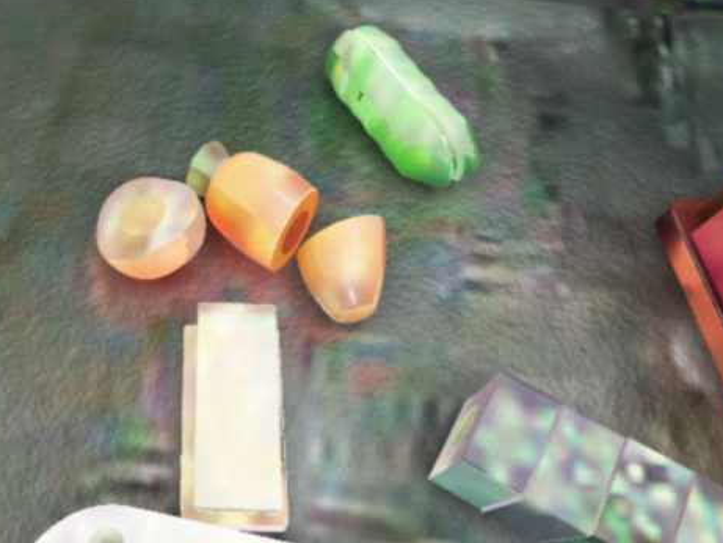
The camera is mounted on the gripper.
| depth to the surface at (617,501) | 179 mm |
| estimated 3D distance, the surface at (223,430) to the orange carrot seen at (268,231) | 81 mm |
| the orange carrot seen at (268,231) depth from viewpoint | 214 mm |
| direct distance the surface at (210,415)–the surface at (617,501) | 131 mm |
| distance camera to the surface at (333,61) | 283 mm |
